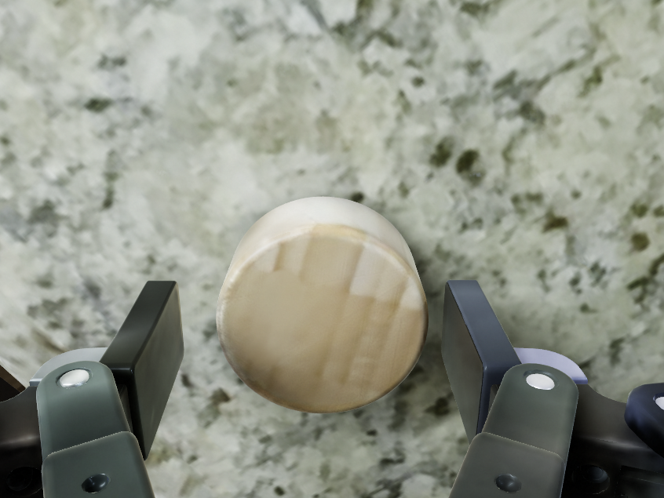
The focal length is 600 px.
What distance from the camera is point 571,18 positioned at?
0.441 ft

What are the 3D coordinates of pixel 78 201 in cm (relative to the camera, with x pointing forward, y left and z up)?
(15.1, 6.4, 1.2)

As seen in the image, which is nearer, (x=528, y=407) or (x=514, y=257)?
(x=528, y=407)

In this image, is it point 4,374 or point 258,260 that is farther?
point 4,374

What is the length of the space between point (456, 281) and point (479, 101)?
43 mm

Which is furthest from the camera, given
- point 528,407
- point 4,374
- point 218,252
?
point 4,374

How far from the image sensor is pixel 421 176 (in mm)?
149

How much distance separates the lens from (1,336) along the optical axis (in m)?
0.166

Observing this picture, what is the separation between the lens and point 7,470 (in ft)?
0.314

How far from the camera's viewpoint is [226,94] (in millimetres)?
141

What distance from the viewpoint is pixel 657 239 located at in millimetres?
156

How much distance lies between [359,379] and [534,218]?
6.0 centimetres

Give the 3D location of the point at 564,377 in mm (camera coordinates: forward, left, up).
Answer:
(102, -39, -21)

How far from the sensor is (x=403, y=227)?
0.154 m

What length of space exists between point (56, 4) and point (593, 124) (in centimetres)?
12.9

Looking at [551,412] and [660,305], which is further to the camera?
[660,305]

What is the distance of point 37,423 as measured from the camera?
0.098 m

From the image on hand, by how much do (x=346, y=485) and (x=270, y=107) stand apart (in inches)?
4.58

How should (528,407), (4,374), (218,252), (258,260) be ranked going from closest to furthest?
(528,407), (258,260), (218,252), (4,374)

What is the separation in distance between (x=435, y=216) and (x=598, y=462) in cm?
7.2

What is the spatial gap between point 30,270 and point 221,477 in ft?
0.272

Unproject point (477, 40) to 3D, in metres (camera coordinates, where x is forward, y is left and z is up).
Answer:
(0.136, -0.034, 0.048)

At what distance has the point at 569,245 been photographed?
15.6cm
